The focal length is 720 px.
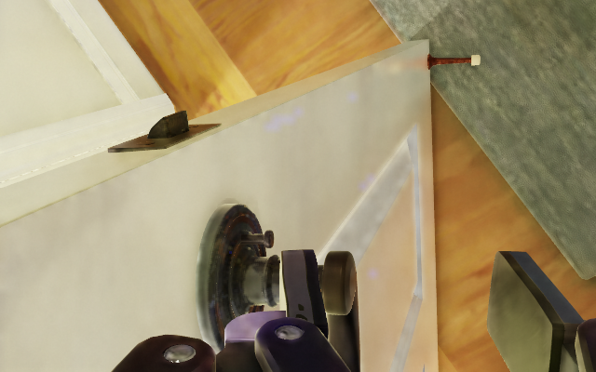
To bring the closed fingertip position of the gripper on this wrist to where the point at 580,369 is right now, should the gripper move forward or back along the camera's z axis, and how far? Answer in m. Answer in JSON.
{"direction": "back", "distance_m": 0.053}

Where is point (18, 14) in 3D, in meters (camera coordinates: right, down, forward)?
(-0.418, -0.257, 1.071)

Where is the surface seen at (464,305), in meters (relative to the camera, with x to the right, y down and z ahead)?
(0.285, 0.205, 1.231)

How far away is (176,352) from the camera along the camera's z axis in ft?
0.381

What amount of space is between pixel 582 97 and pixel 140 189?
999mm

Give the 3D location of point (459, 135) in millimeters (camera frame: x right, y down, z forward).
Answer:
(262, -82, 1164)

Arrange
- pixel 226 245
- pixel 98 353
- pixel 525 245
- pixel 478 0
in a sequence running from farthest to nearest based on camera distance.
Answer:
pixel 525 245 → pixel 478 0 → pixel 226 245 → pixel 98 353

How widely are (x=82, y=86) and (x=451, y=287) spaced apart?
0.691 metres

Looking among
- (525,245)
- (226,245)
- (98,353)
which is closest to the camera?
(98,353)

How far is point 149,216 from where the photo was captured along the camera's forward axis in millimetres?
239

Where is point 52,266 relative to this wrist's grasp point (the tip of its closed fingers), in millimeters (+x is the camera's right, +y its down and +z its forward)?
(-89, -4, 16)

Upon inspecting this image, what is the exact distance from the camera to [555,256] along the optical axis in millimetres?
1168

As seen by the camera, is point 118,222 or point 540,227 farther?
point 540,227

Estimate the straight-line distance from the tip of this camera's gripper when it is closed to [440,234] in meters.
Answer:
1.064

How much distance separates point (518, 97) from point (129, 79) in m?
0.636

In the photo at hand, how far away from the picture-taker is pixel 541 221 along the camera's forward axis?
1.156 m

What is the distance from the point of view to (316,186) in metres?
0.447

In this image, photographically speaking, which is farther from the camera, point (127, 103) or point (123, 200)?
point (127, 103)

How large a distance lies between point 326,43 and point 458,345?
56.9 centimetres

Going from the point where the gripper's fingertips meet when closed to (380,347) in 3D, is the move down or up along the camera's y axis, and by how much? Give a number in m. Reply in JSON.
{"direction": "down", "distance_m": 0.126}

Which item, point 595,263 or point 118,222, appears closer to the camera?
point 118,222

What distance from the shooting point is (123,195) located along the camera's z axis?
0.731 feet

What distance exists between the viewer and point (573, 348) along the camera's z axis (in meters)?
0.132

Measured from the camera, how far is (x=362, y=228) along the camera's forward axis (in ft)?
2.043

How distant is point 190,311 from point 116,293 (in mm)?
54

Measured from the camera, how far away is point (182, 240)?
263 mm

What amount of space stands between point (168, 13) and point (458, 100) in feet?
1.710
